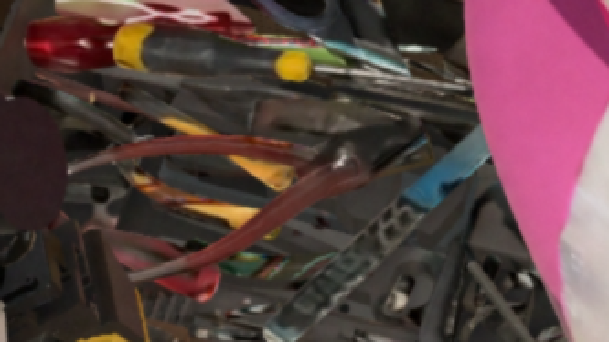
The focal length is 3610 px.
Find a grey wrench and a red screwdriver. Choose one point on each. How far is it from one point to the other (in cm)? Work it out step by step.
Grey wrench: pixel (438, 319), depth ≈ 193.6 cm
Red screwdriver: pixel (81, 44), depth ≈ 199.6 cm
Gap across the image ≈ 25.3 cm
Depth gap = 199.6 - 193.6 = 6.0 cm
Total distance = √(gap across the image² + depth gap²) = √(25.3² + 6.0²) = 26.0 cm
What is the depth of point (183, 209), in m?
1.948
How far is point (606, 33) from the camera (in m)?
1.556
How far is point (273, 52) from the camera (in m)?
1.977
